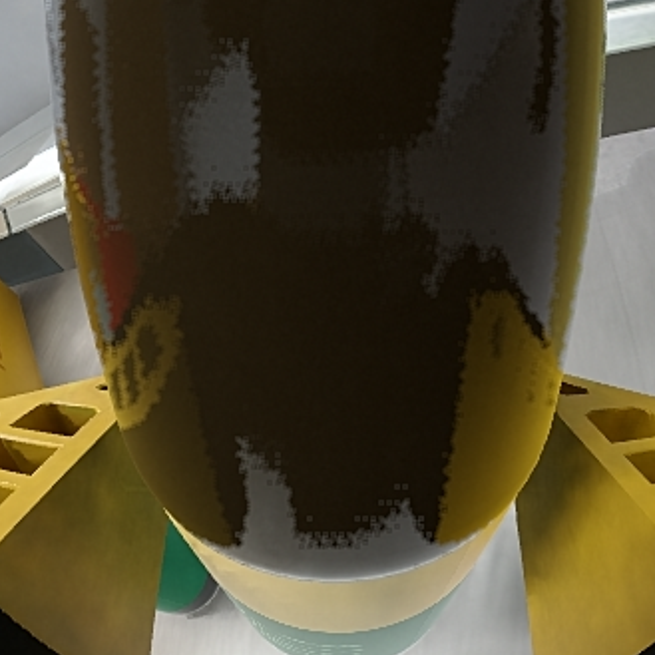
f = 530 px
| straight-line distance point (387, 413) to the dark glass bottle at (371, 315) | 0.9 cm |
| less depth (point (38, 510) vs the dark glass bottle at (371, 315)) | the dark glass bottle at (371, 315) |
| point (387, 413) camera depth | 3.7 cm |
